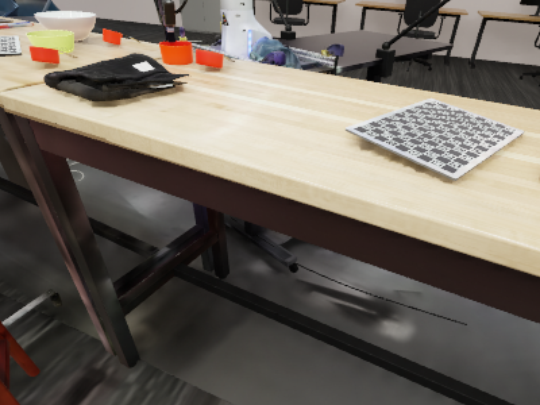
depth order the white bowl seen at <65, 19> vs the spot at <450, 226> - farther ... The white bowl seen at <65, 19>
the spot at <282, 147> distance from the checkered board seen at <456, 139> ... 0.30 m
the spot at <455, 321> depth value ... 1.42 m
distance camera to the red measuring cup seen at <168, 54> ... 1.08 m
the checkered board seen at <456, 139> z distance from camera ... 0.61 m
